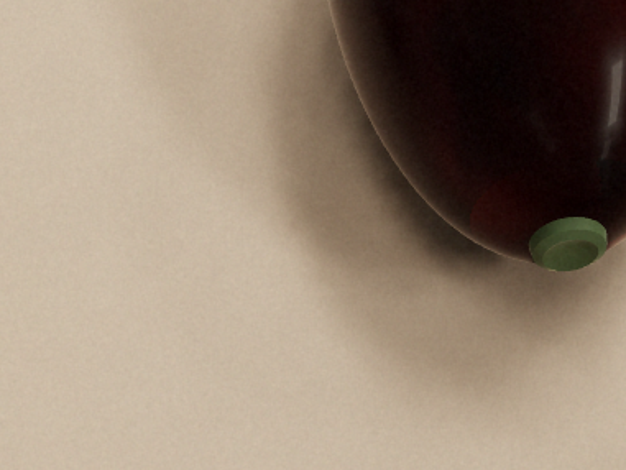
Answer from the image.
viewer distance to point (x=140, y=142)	24.1 centimetres
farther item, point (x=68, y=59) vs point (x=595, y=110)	Point (x=68, y=59)
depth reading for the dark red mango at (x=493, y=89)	18.7 centimetres
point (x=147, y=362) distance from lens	21.4 centimetres
